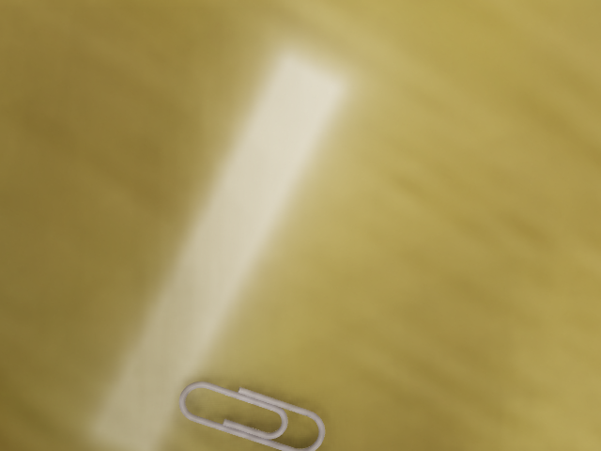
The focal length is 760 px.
[INFO] depth of the white paper clip at [263, 403] (cm): 14
[INFO] distance camera to the spot at pixel [5, 146] (cm): 13
[INFO] sensor-to-spot at pixel [518, 242] distance (cm): 15
[INFO] the spot at pixel [100, 291] range from camera (cm): 14
[INFO] d(the spot at pixel [100, 291], the white paper clip at [263, 403]) (cm): 4
